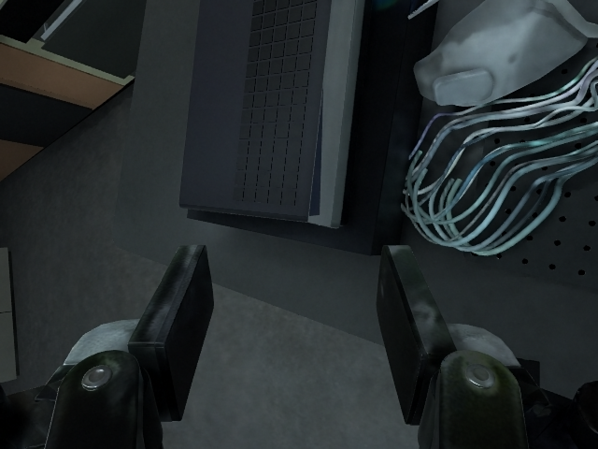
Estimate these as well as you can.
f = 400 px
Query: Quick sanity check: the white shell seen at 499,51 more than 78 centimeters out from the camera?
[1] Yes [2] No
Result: 2
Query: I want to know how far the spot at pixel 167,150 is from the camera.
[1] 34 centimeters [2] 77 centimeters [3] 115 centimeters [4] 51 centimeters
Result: 2
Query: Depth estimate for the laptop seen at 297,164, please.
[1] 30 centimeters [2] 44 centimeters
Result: 2
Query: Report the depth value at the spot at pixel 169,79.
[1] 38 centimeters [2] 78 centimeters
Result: 2
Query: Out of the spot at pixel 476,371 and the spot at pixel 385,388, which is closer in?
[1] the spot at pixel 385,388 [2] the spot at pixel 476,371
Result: 2
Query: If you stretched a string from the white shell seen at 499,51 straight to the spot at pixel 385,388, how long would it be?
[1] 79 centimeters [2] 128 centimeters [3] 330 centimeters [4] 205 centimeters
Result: 2
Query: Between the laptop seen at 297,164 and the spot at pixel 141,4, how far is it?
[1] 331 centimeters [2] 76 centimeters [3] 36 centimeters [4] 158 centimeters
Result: 4
